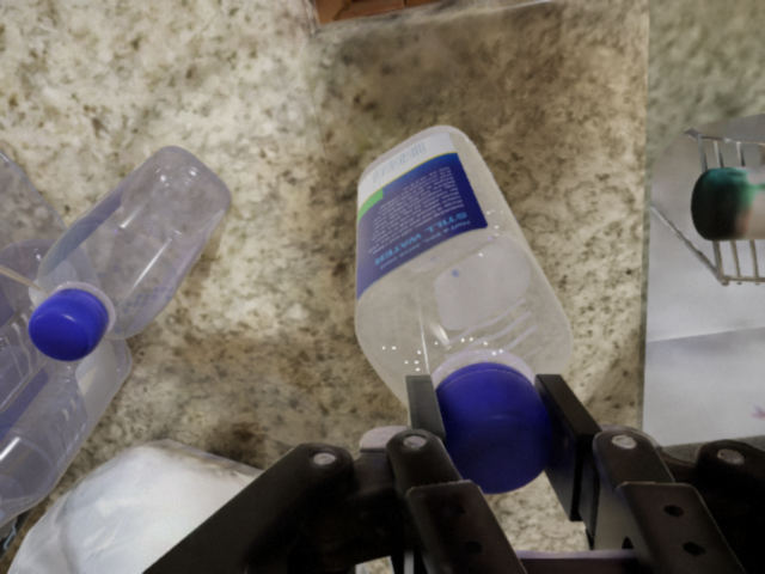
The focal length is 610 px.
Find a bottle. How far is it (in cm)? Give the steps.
Location: (142, 236)
Opposite edges: (94, 204), (184, 279)
Span in pixels = sqrt((184 - 94)^2 + (279 - 204)^2) = 117 px
Physical span: about 5.9 cm
Distance = focal length * physical span / span in pixels = 610 * 5.9 / 117 = 30.8 cm
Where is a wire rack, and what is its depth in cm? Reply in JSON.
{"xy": [738, 278], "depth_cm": 49.0}
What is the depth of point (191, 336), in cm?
49.0
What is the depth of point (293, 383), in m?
0.51
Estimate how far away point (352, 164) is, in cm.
41.6
